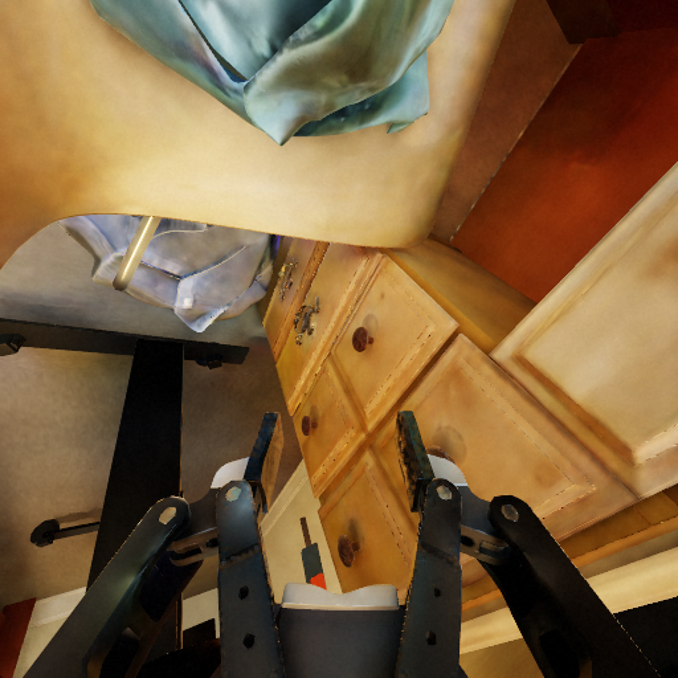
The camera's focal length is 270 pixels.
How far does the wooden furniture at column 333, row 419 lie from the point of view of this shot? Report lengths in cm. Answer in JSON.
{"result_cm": 40.5}
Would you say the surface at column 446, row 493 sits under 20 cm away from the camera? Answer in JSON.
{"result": true}
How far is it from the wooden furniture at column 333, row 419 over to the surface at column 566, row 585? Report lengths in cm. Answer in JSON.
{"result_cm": 34.6}
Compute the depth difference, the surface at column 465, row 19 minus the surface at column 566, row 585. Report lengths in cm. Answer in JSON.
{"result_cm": 16.3}
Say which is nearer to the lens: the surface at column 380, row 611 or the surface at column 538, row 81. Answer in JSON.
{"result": "surface at column 380, row 611"}
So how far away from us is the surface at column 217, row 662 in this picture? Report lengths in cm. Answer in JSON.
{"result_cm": 34.7}
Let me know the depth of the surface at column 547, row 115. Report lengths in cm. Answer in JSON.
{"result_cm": 68.8}
